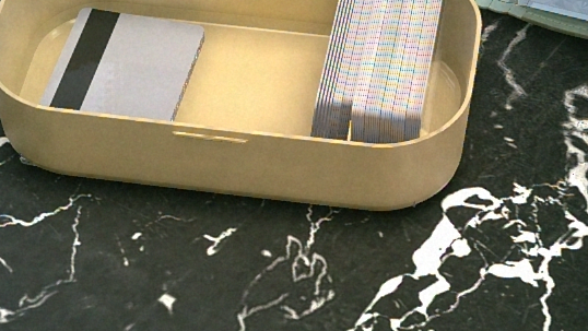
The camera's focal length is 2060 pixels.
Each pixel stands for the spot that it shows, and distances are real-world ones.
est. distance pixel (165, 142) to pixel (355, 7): 9.0 cm.
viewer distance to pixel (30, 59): 84.9 cm.
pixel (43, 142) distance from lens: 79.2 cm.
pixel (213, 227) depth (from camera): 79.4 cm.
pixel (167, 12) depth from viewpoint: 86.4 cm.
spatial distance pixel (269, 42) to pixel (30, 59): 9.9 cm.
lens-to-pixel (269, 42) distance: 85.7 cm.
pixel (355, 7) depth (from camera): 79.3 cm.
